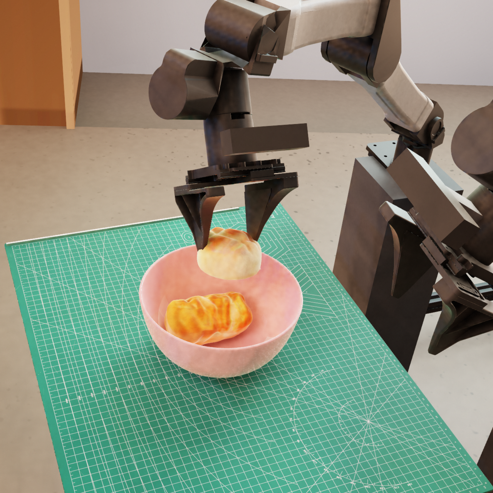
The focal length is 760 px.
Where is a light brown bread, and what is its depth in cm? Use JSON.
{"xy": [244, 253], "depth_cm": 87.3}
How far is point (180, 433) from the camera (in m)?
0.872
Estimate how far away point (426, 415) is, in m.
0.926
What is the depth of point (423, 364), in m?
2.037
